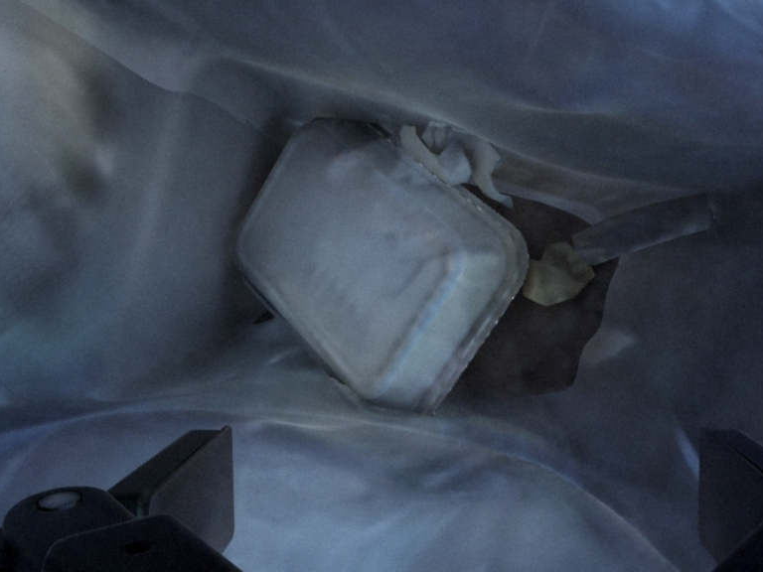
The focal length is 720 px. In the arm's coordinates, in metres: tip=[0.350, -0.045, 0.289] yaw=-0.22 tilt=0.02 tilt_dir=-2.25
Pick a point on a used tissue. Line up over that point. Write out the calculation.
Used tissue: at (477, 160)
Spot straight below the gripper: (463, 300)
Gap right in the image ≈ 0.010 m
Gap up in the image ≈ 0.090 m
Image right, in the arm's axes = (cos(yaw), sin(yaw)) = (cos(-0.22), sin(-0.22)) = (0.976, -0.218)
Image up, in the arm's axes = (-sin(yaw), cos(yaw)) = (0.218, 0.976)
Move = gap right × image right + gap up × image up = 0.010 × (0.976, -0.218) + 0.090 × (0.218, 0.976) = (0.029, 0.086) m
New position = tip + move = (0.350, -0.045) + (0.029, 0.086) = (0.379, 0.041) m
Length of the move = √(0.029² + 0.086²) = 0.091 m
Lined up to begin with (within 0.02 m)? 0.091 ≥ 0.02, so no
